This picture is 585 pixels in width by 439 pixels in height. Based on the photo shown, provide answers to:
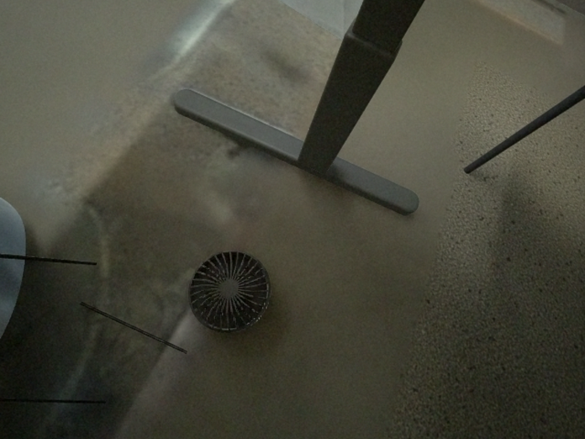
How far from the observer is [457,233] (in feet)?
2.578

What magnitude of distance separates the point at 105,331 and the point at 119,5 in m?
0.859

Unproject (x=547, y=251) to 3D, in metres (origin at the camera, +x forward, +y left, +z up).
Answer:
(0.821, -0.701, -0.087)

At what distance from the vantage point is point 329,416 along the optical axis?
587 mm

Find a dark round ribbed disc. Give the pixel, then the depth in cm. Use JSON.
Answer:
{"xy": [221, 295], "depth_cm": 56.3}

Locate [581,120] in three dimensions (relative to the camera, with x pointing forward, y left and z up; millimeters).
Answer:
(1038, -1007, 345)

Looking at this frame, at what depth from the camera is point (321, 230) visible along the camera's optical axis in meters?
0.717

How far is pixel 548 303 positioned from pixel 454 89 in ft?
2.242

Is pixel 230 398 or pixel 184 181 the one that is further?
pixel 184 181

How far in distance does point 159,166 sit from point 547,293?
102.7 centimetres

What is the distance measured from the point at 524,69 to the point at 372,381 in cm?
118.9

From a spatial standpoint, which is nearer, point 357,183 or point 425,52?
point 357,183

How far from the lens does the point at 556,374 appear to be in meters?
0.704

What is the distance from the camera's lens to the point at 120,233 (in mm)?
629

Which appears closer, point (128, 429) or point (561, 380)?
point (128, 429)

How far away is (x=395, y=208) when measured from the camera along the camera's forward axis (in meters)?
0.749

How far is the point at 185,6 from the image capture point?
0.875 m

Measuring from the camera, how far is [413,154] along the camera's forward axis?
0.848 metres
